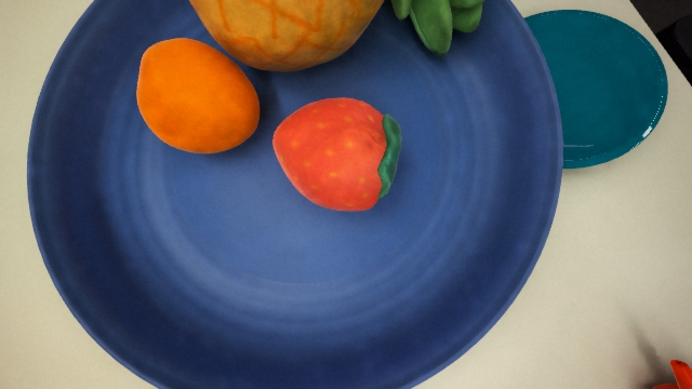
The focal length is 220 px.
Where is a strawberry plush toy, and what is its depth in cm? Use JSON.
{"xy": [311, 152], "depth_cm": 7.9}
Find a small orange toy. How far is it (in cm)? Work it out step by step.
Location: (188, 104)
Edge pixels: (197, 41), (197, 153)
Span in the image = 153 − 41 = 112 px
Physical span ≈ 5.0 cm
Distance from the camera = focal length × physical span / span in the image = 220 × 5.0 / 112 = 9.8 cm
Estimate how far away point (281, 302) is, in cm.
12.0
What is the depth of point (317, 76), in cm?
14.0
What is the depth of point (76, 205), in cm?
11.0
